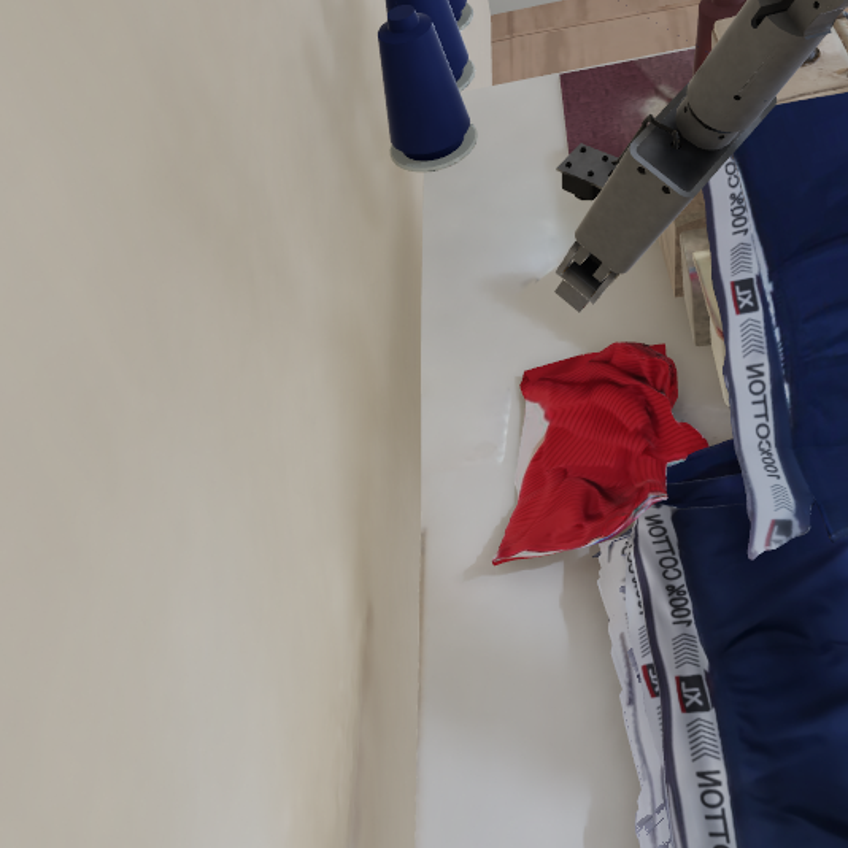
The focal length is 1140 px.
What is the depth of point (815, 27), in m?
0.53
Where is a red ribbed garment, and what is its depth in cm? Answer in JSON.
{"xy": [572, 475], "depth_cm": 92.1}
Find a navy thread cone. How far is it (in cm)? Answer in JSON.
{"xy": [421, 72], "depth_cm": 98.8}
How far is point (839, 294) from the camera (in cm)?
86.5
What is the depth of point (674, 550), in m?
0.83
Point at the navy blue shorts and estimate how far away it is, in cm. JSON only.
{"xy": [655, 710], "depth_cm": 75.1}
